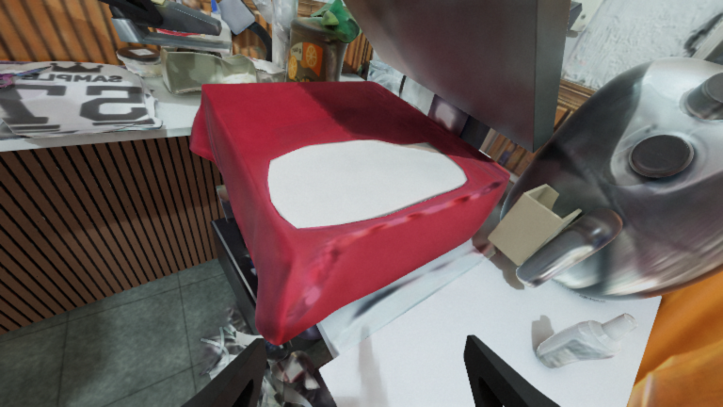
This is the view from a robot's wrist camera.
the depth at the small clear bottle at pixel x=588, y=338? (in centimeters) Answer: 27.8
Pick the nearer of the spot at x=267, y=277 and the red cloth at pixel x=293, y=118. Answer: spot at x=267, y=277
what's the real distance the red cloth at pixel x=293, y=118 to the white transfer paper at pixel x=351, y=172
(in centimeters) Answer: 15.7
What's the as-the-crow-flies distance from the small clear bottle at pixel x=588, y=338 to the spot at x=267, y=277? (in centimeters) Answer: 33.8
Pick the nearer of the white transfer paper at pixel x=351, y=172 and the spot at x=139, y=74. Answer: white transfer paper at pixel x=351, y=172
Measure how far the spot at x=687, y=159 and the spot at x=550, y=285 are from each other. (in centimeters) Answer: 24.1
Give me the depth of the spot at x=436, y=257. (in centimeters) Answer: 41.4
